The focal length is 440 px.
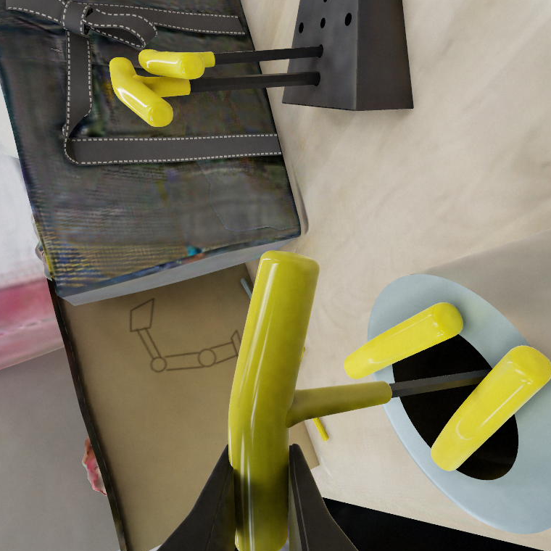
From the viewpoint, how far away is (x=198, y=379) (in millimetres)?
752

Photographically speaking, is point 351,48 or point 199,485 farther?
point 199,485

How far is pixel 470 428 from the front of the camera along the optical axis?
0.143 metres

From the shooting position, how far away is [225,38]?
55.4 cm

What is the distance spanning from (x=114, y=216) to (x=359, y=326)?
307mm

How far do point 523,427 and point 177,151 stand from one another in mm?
450

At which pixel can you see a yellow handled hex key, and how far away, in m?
[425,328], 0.151 m

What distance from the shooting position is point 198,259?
554 mm

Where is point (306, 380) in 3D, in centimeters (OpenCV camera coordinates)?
(5.0, 17.1, 71.9)

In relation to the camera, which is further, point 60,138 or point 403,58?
point 60,138

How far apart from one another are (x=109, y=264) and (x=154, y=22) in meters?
0.277

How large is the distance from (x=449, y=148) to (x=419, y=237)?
0.273 ft

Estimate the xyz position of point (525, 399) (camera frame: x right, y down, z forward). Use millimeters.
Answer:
(71, 36, 126)

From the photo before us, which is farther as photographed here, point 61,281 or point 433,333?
point 61,281

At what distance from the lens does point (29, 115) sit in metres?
0.408

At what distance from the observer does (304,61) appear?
1.337 ft

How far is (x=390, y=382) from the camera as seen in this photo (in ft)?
0.673

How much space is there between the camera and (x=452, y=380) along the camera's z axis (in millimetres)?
137
